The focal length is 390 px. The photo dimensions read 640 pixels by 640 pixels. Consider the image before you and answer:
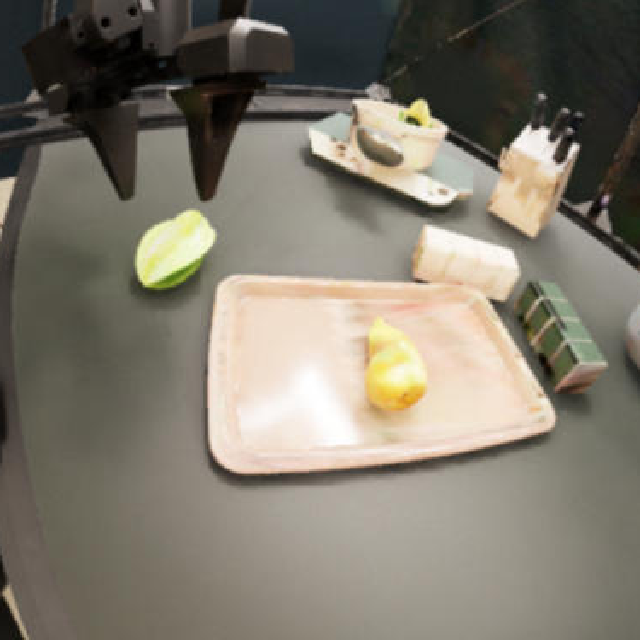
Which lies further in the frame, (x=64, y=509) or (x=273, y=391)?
(x=273, y=391)

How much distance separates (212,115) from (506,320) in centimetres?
28.0

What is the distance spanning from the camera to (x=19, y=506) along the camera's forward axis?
0.145 meters

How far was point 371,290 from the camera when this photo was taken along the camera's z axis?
298 mm

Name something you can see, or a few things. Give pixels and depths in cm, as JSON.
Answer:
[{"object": "dark green striped block", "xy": [558, 355], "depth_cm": 25.3}, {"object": "pink tray", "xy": [316, 354], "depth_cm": 25.4}, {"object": "knife block", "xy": [514, 205], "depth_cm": 43.4}, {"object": "white box", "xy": [442, 260], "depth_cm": 31.1}, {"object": "green star fruit", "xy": [169, 241], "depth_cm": 25.4}, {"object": "cream container", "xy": [408, 152], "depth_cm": 40.0}]

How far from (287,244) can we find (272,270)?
0.130ft

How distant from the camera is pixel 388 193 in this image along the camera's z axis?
0.450 meters

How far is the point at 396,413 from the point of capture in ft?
0.751

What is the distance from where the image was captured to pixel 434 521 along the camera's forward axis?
0.182 meters

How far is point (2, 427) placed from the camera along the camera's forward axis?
170 millimetres

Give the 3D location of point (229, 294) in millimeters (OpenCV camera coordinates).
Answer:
(-63, -17, 266)

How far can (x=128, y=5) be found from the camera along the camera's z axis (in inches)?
4.98

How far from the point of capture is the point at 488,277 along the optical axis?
1.027 ft

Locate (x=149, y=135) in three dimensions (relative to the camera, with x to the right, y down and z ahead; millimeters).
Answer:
(-246, -241, 464)

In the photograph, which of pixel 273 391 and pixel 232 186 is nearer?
pixel 273 391

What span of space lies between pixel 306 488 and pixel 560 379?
0.198 meters

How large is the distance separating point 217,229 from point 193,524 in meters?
0.247
